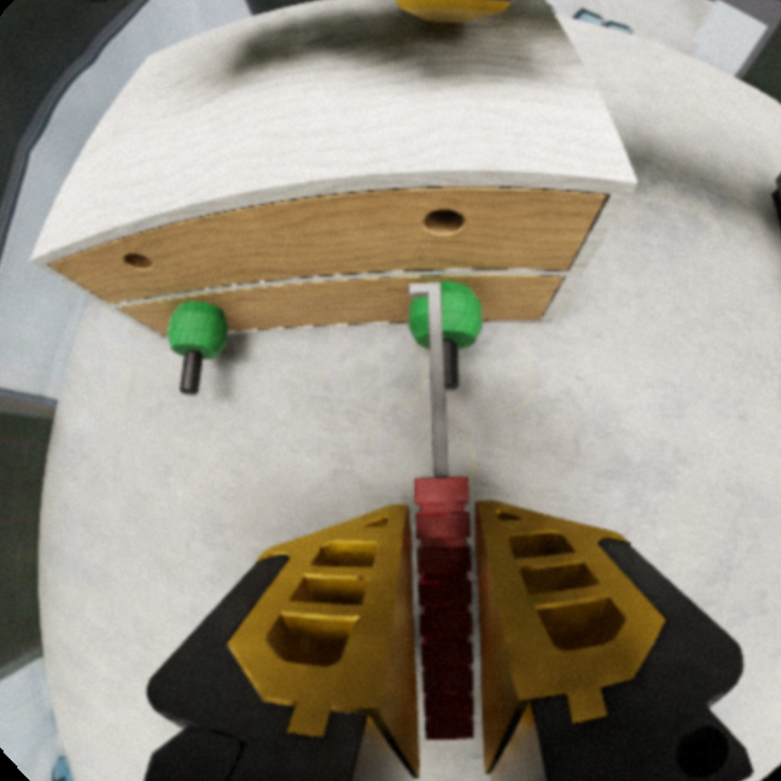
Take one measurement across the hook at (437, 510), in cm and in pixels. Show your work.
Actual size ≈ 1.1 cm
Opposite edges: (416, 511), (468, 509)
Apparent size = √((468 - 416)² + (511 - 509)²) = 52 px
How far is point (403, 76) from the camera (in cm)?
9.5
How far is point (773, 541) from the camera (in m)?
0.15
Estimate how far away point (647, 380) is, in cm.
17.2
